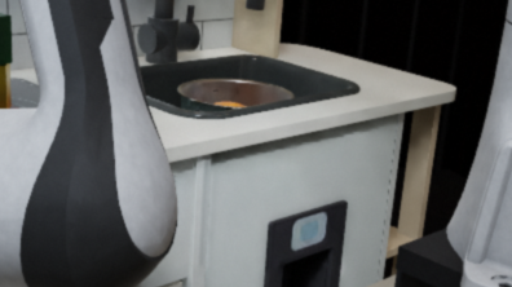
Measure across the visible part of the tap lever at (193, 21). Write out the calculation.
Physical span ≈ 4.9 cm
Edge pixels: (193, 5), (193, 50)
Apparent span = 50 − 5 = 45 px
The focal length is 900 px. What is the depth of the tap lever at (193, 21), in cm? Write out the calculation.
Distance = focal length × physical span / apparent span = 900 × 4.9 / 45 = 98.0 cm
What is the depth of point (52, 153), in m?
0.413
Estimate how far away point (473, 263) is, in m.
0.510
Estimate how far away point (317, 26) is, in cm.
222.2
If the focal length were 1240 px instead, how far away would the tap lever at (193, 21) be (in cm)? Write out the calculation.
Distance = focal length × physical span / apparent span = 1240 × 4.9 / 45 = 135.0 cm
